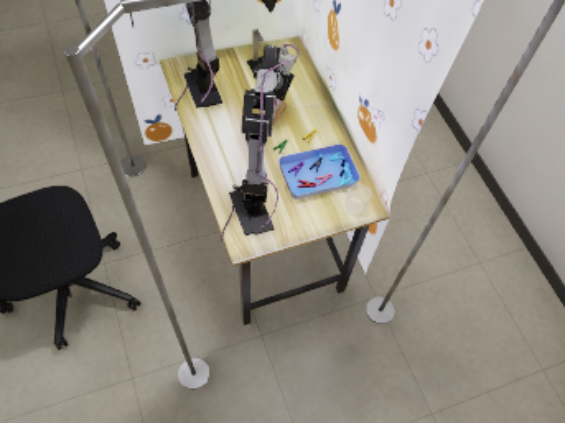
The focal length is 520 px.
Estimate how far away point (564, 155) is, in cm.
234.4
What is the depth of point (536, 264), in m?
2.715
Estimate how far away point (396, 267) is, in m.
2.647
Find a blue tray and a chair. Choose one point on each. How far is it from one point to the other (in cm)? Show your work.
Blue tray: at (305, 170), depth ≈ 196.2 cm
Chair: at (40, 221), depth ≈ 207.1 cm
Gap in the image plane ≈ 107.2 cm
Depth gap = 207.1 − 196.2 = 10.9 cm
Total distance = √(gap in the image plane² + depth gap²) = √(107.2² + 10.9²) = 107.8 cm
